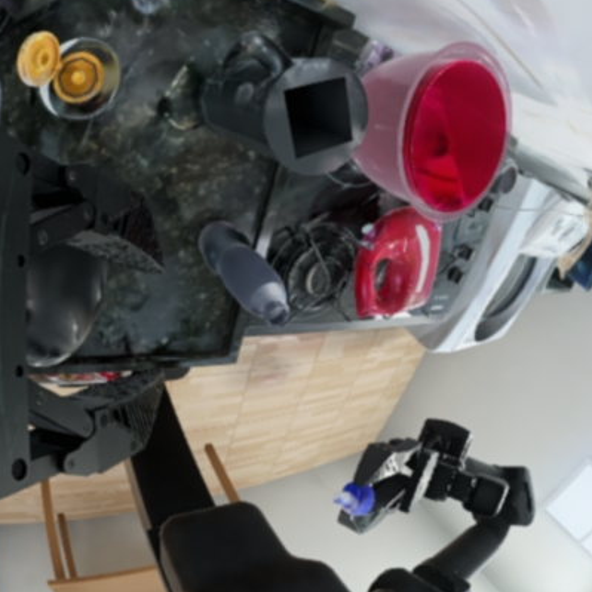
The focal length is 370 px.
From the lens, point 112,290 is about 48 cm away.
The depth at the dark grey container at pixel 321,110 is 34 cm.
Seen from the camera, the translucent pink bowl at pixel 374,147 lies at a depth of 38 cm.
The detergent bottle at pixel 261,281 lies at roughly 39 cm from the camera.
Measured from the camera, point 224,264 is 43 cm away.
Out of point 178,233 and point 500,204, the one further from the camera is point 500,204.
